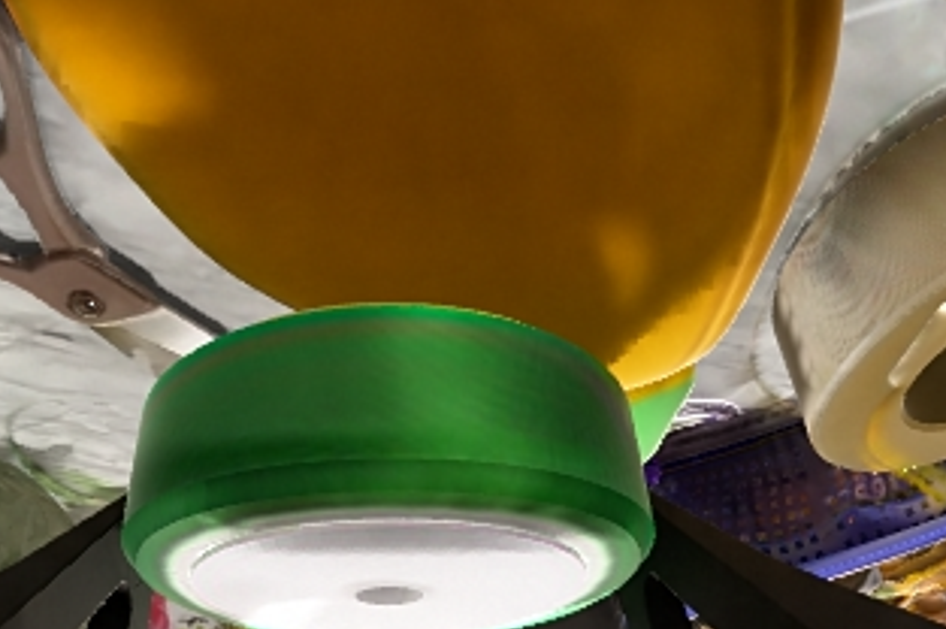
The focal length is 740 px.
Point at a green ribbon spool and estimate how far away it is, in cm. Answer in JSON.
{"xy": [418, 515], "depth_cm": 7.8}
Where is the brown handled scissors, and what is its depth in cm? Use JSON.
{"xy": [104, 300], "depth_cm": 20.8}
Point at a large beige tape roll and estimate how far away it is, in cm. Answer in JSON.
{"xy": [887, 337], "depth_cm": 16.5}
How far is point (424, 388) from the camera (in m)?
0.078
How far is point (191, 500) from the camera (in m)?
0.078
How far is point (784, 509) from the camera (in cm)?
27.0
